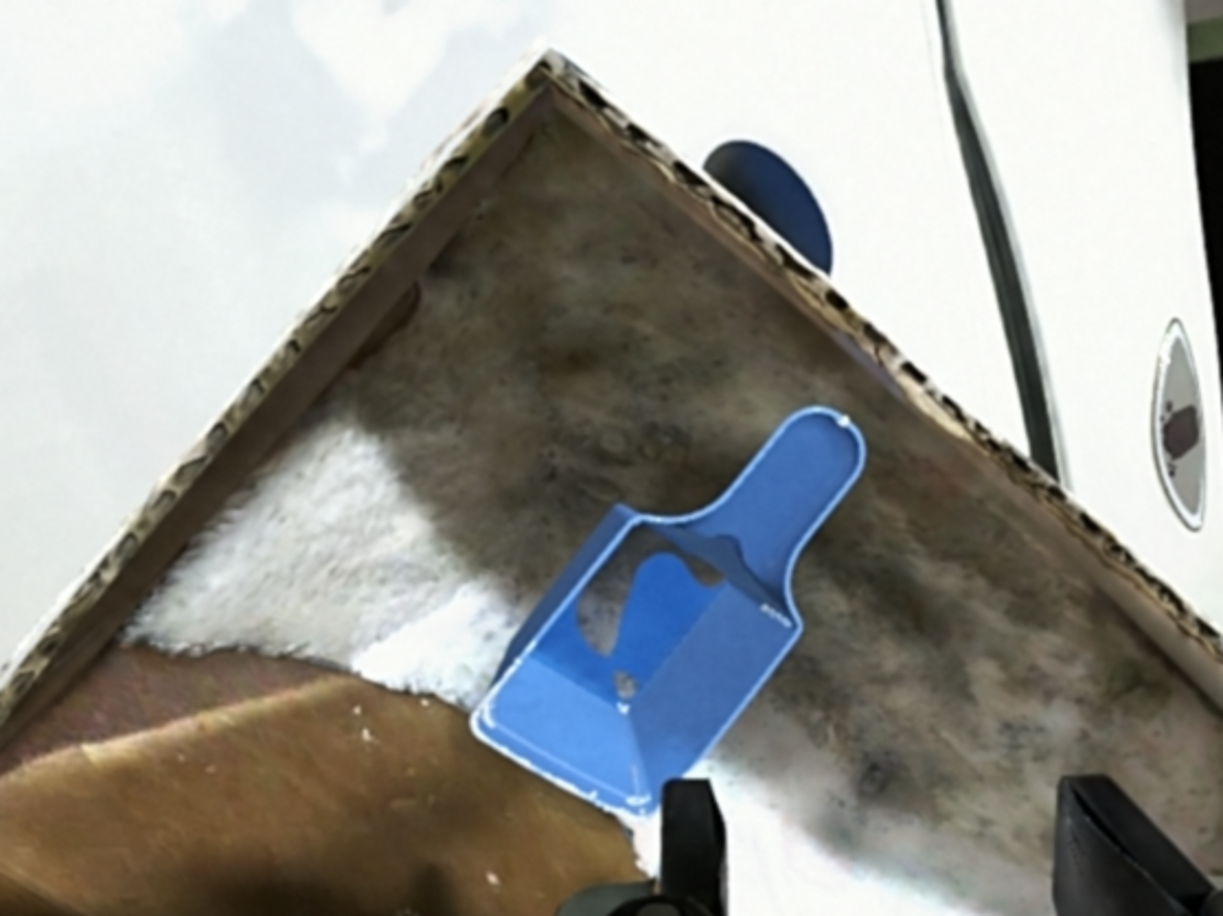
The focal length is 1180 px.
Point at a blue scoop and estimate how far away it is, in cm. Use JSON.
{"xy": [735, 625], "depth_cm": 34.8}
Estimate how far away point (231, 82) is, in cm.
37.8
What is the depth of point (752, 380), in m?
0.322
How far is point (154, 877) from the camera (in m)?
0.215
